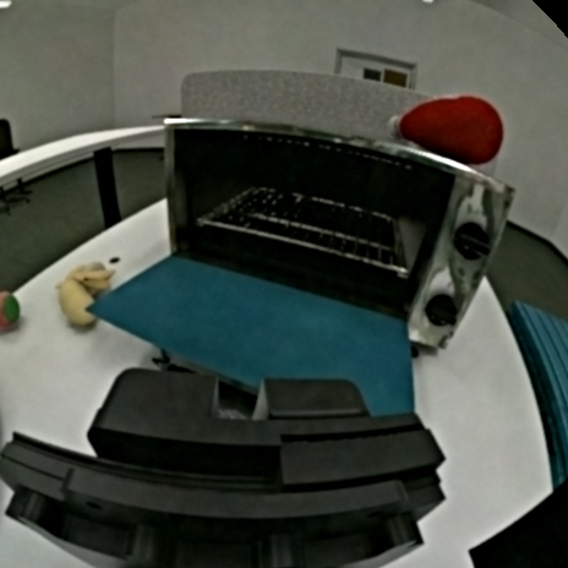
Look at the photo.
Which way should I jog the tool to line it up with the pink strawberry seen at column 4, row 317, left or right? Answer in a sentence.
Relative to my fingers, the pink strawberry seen at column 4, row 317 is on my left.
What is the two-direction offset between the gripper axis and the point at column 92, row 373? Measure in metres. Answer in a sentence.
To center the point at column 92, row 373 on the tool axis, the gripper moves 0.146 metres to the left and 0.048 metres down.
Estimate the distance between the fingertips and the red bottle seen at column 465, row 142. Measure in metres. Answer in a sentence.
Distance from the claw tips to the red bottle seen at column 465, row 142 is estimated at 0.303 metres.
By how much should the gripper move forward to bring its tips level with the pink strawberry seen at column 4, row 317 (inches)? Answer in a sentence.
In the pointing direction, the distance still to close between the jaws and the pink strawberry seen at column 4, row 317 is 4.7 inches.
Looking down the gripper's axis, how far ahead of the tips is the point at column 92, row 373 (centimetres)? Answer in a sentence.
The fingertips would draw level with the point at column 92, row 373 after a forward move of 8.3 centimetres.
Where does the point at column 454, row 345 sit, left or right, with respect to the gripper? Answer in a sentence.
The point at column 454, row 345 lies to the gripper's right.
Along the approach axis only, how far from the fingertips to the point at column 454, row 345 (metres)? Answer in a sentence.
To be level with the point at column 454, row 345, the gripper must still advance 0.123 metres.
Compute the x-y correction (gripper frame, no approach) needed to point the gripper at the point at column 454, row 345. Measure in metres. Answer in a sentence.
Aligning the claw with the point at column 454, row 345 in the tool frame takes 0.279 metres to the right and 0.057 metres down.
